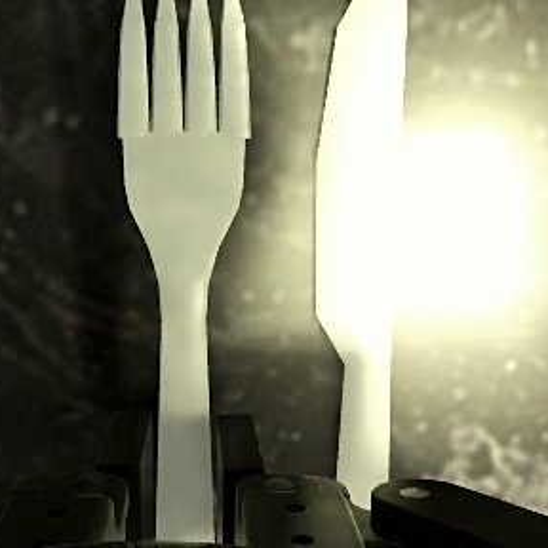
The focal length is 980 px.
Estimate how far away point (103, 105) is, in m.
0.188
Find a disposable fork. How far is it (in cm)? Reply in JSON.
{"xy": [202, 200], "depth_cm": 17.5}
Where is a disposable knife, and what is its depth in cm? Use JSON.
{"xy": [371, 115], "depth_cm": 18.7}
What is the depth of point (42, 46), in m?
0.187
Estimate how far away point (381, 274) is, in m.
0.191
